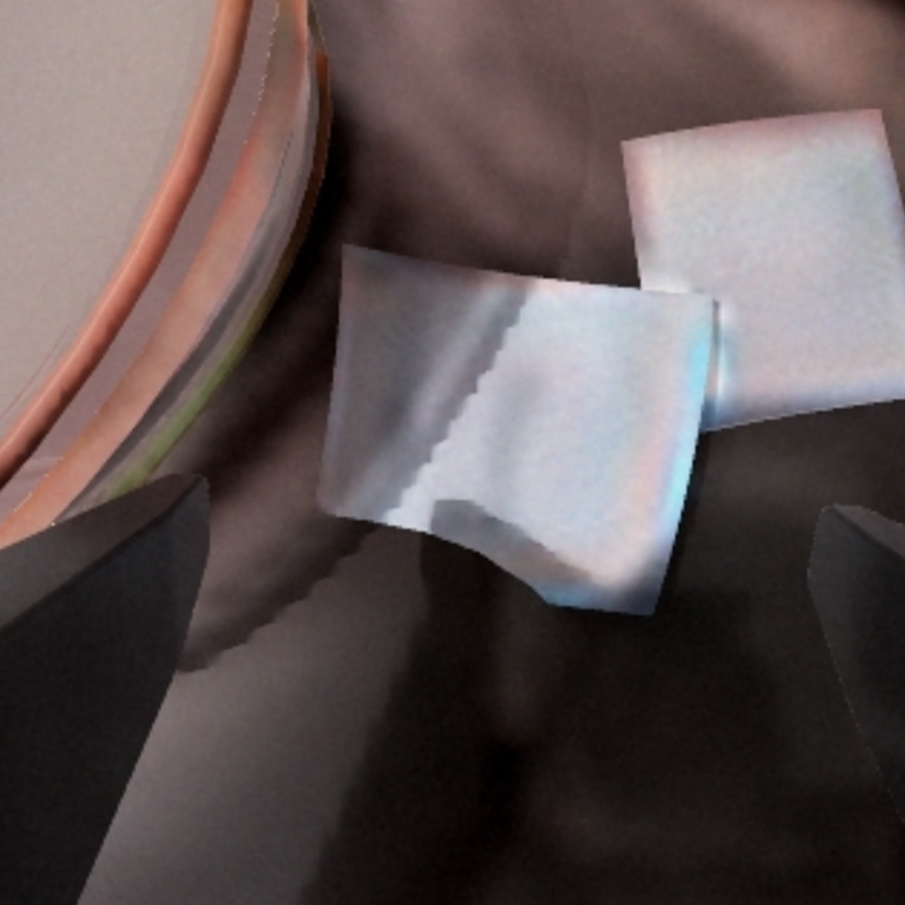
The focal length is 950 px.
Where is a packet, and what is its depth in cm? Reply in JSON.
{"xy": [739, 188], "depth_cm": 15.6}
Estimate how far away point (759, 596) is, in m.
0.148
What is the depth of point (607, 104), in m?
0.161
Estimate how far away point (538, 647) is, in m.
0.147
